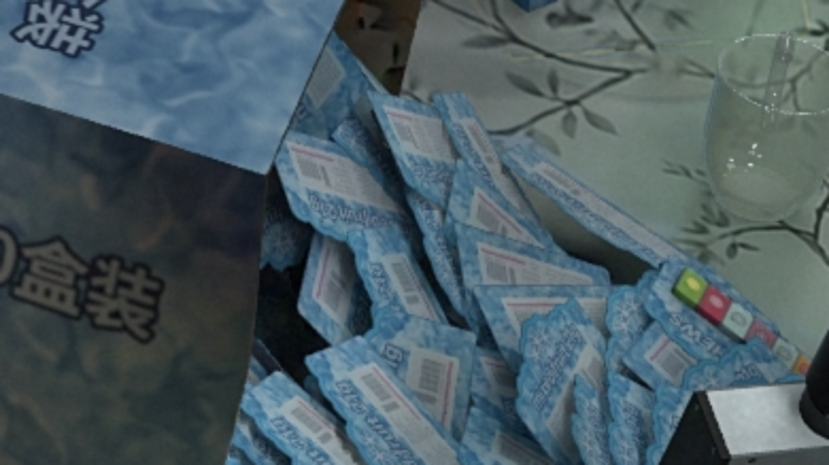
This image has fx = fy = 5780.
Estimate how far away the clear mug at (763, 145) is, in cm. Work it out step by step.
Physical size ~ 11.8 cm
Edges: (743, 217), (795, 38)
Size in the image = sqrt((795 - 743)**2 + (217 - 38)**2) = 186 px
Distance = focal length * physical size / size in the image = 5780 * 11.8 / 186 = 366.7 cm
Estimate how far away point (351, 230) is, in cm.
334.8
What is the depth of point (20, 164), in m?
3.07
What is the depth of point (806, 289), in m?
3.60
